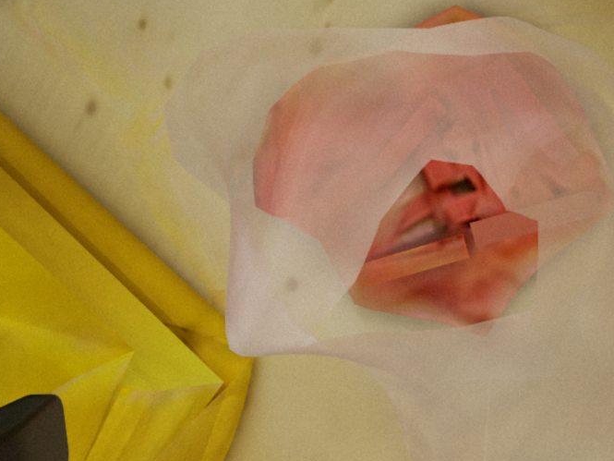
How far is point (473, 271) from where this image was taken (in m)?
0.326

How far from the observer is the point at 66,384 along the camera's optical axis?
0.277 m

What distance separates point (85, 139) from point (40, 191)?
3.8 centimetres

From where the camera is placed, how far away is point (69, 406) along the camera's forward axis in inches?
11.00

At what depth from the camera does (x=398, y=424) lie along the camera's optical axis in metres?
0.344

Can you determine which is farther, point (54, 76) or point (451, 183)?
point (54, 76)

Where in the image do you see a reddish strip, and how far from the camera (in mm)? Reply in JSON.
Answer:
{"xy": [428, 254], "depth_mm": 328}

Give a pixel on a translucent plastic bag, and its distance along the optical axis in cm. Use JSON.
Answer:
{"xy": [565, 122], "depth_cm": 28.7}

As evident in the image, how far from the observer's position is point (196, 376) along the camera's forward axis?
0.336 meters

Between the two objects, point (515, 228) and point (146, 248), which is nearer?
point (515, 228)

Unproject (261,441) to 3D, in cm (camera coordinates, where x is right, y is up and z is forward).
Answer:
(-2.1, -9.8, 37.7)

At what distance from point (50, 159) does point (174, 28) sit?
10.5cm

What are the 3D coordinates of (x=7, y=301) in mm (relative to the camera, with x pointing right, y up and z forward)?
(-108, -26, 294)

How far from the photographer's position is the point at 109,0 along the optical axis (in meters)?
0.436

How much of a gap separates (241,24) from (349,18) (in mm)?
59

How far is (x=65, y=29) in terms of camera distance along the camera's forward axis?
1.482ft

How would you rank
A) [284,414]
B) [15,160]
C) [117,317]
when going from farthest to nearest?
[15,160]
[284,414]
[117,317]

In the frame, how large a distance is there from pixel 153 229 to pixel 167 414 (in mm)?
120

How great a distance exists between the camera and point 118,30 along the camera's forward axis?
0.432m
